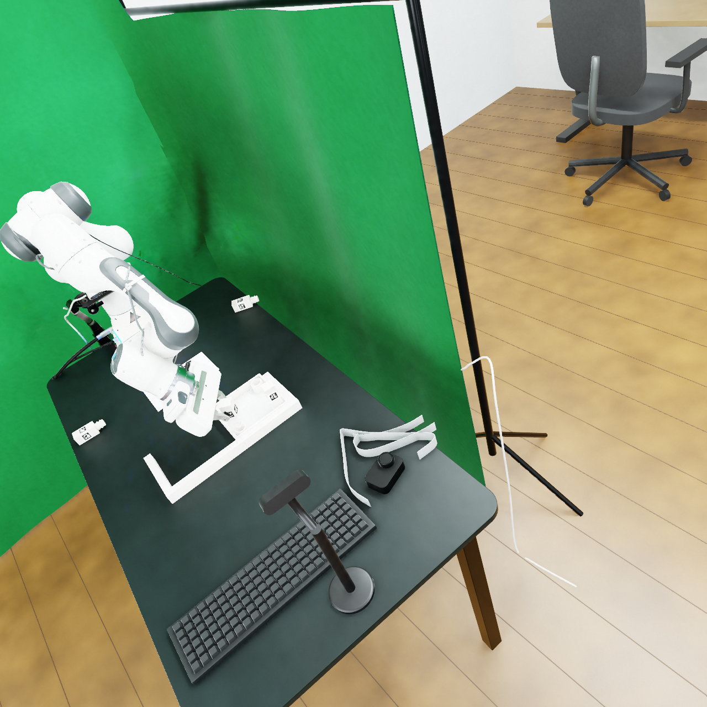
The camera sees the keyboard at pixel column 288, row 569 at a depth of 1.14 metres.
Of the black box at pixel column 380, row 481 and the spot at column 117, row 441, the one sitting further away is the spot at column 117, row 441.
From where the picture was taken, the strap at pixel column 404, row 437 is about 1.30 metres away.
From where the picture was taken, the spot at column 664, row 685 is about 1.47 metres away.
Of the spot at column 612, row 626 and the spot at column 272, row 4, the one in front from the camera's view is the spot at column 272, row 4.
